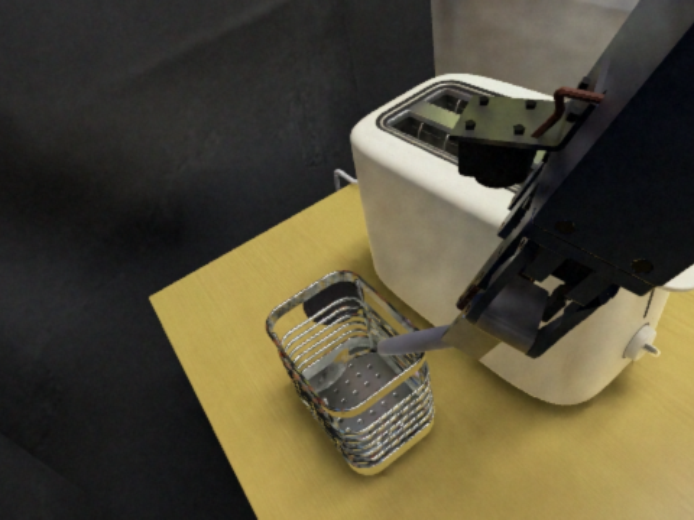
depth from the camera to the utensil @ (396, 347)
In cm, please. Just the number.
30.1
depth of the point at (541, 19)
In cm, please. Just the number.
39.4
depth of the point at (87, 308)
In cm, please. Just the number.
59.2
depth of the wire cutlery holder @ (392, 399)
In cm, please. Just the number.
38.3
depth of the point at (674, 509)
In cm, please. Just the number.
30.8
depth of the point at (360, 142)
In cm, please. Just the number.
36.5
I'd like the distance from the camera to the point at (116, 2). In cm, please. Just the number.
43.3
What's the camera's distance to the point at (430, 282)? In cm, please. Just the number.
38.1
